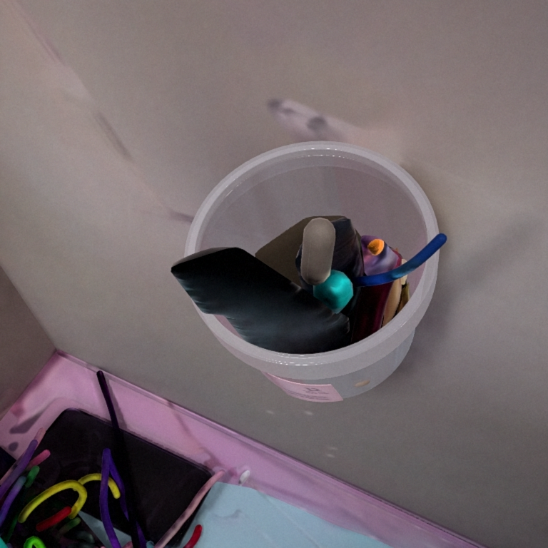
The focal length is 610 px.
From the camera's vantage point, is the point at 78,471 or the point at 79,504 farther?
the point at 78,471

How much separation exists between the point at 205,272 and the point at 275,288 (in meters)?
0.025

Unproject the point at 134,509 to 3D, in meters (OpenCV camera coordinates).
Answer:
(-0.132, 0.222, 0.572)

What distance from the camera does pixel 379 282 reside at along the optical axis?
218 millimetres

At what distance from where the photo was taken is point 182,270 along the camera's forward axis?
149mm

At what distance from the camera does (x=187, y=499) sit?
0.592m

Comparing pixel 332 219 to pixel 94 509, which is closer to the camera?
pixel 332 219

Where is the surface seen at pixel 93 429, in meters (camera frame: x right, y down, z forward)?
(-0.187, 0.162, 0.630)

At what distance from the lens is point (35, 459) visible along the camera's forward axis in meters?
0.563

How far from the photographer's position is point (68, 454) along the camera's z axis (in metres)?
0.613

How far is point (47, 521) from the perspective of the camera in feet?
1.738

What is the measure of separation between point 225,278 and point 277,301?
25 millimetres

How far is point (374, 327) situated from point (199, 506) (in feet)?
1.368

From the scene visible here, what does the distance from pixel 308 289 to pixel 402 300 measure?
5.2 cm

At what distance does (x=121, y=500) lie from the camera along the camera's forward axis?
1.886ft

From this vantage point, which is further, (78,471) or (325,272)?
(78,471)

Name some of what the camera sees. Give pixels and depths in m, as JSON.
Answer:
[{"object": "long black pipe cleaner", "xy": [126, 484], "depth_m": 0.585}, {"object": "loose purple pipe cleaner", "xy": [115, 543], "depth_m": 0.542}]

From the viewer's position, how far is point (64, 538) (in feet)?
1.812
